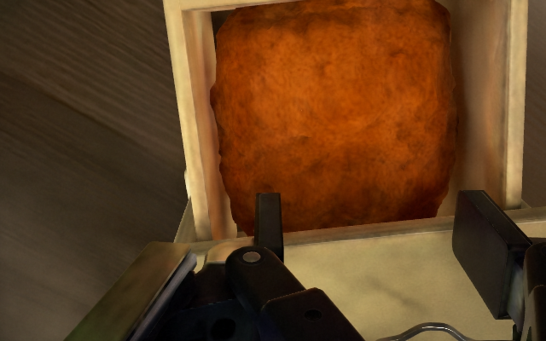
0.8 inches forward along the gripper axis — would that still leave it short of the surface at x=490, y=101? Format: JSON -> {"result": true}
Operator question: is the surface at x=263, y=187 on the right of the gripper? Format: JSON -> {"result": false}
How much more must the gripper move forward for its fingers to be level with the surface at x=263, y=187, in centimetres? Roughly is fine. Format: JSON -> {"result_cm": 4}
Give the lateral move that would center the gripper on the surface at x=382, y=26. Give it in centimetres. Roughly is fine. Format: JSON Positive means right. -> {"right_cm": 1}
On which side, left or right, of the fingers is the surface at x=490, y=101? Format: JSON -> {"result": "right"}
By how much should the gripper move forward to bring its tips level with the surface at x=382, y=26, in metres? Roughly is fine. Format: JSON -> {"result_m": 0.05}
